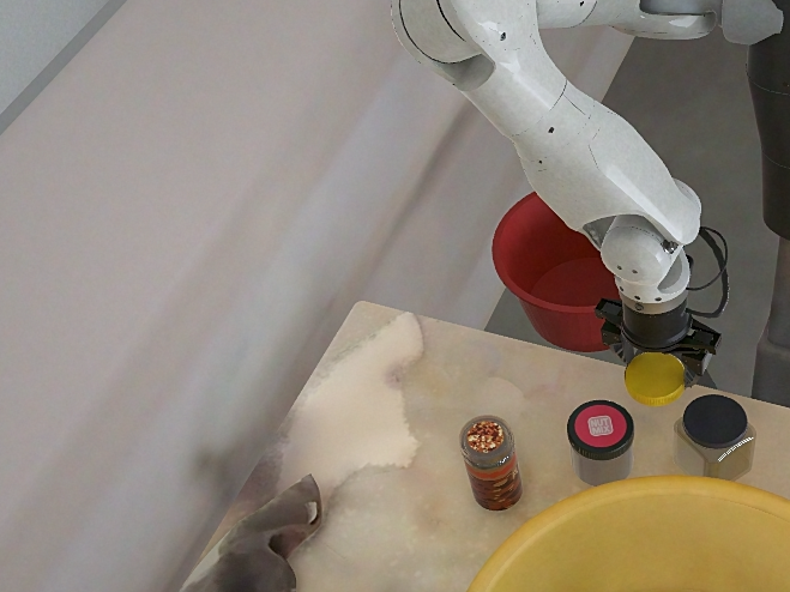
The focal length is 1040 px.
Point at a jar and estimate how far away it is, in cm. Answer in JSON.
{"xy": [505, 493], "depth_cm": 128.3}
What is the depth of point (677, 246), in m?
1.060
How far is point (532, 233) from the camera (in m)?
2.378
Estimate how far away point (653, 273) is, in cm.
105.5
